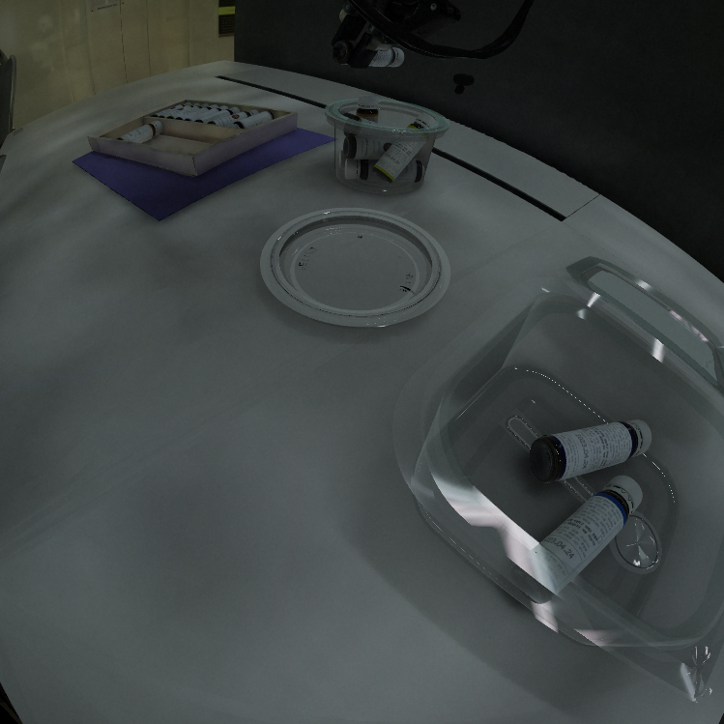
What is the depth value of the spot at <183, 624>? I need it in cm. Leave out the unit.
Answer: 12.3
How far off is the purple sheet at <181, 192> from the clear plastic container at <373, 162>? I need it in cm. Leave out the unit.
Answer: 19.5
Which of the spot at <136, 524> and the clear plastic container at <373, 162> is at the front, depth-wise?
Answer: spot at <136, 524>
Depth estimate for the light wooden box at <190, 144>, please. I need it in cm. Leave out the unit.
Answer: 40.1
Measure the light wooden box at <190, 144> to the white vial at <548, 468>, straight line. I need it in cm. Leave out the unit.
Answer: 52.3
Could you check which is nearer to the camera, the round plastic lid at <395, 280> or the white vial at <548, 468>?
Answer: white vial
